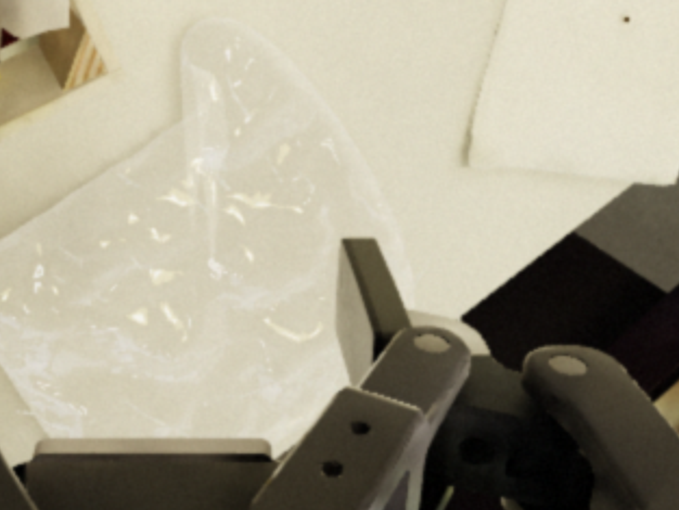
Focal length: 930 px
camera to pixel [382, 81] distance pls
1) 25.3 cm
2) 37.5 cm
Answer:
2) 37.5 cm
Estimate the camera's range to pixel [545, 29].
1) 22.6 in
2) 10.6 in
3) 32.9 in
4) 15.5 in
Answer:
4) 15.5 in
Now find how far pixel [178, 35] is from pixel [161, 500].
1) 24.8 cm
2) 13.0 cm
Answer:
1) 24.8 cm
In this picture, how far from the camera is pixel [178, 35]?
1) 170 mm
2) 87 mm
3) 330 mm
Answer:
3) 330 mm
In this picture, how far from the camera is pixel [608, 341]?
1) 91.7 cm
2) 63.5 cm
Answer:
2) 63.5 cm
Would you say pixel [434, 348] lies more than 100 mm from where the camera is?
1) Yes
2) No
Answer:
1) Yes
